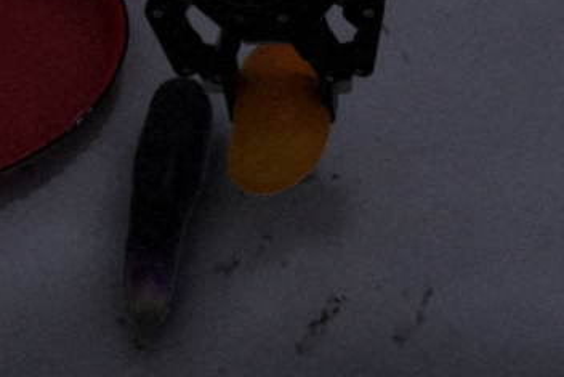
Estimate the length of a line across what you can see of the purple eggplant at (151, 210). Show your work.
Physical size ≈ 3.6 cm
Opposite edges: (130, 206), (187, 218)
Apparent size = sqrt((187 - 130)^2 + (218 - 206)^2) = 58 px
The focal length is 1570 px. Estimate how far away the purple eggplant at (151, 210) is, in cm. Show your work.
Depth = focal length * physical size / apparent size = 1570 * 3.6 / 58 = 97.4 cm
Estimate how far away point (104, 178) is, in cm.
102.2
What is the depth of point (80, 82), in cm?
108.5
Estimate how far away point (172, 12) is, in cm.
91.3
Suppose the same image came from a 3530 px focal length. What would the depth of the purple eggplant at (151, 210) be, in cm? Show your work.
Depth = focal length * physical size / apparent size = 3530 * 3.6 / 58 = 219.1 cm
